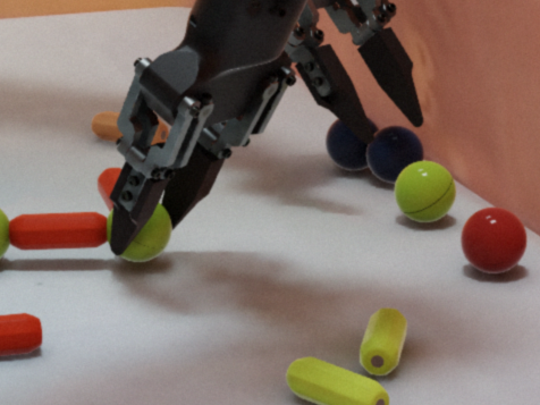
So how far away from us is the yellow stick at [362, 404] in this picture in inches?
About 33.5 inches
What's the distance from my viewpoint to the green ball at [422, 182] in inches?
About 43.1 inches
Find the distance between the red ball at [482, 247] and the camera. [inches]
About 40.1 inches
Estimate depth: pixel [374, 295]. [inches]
About 39.6 inches
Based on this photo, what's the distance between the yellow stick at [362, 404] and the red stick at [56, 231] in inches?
About 9.7 inches
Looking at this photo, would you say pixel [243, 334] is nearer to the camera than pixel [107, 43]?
Yes
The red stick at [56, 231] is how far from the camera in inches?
About 40.6 inches
